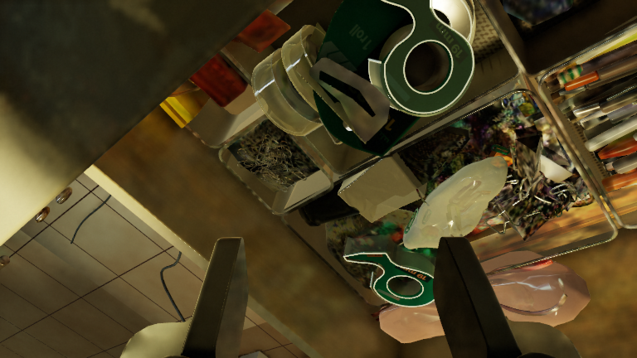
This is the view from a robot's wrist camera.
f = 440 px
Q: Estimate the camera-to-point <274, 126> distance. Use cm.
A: 35.4 centimeters
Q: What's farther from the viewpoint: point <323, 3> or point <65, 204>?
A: point <65, 204>
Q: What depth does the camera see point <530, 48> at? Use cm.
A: 29.8 centimeters
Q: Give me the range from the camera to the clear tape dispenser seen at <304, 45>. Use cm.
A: 29.6 centimeters
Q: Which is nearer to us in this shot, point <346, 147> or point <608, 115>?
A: point <608, 115>
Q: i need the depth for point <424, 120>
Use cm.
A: 31.9 centimeters
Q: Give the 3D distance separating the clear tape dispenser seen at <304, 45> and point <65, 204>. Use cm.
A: 173.7 centimeters
